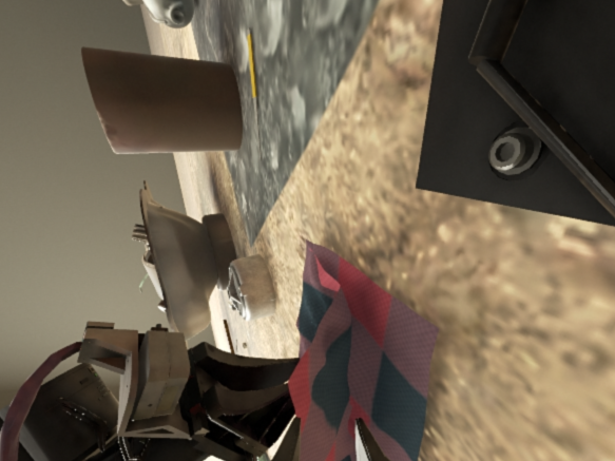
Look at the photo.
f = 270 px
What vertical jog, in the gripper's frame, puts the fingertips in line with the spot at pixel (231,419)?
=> 36 millimetres down.
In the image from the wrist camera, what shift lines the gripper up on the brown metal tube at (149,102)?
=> 198 millimetres left, 276 millimetres up.
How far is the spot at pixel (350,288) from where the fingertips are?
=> 108 millimetres.
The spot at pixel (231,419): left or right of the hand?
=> Left.
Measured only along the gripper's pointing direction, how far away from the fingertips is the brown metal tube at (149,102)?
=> 170 millimetres.
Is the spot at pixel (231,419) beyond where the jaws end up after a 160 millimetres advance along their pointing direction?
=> No.
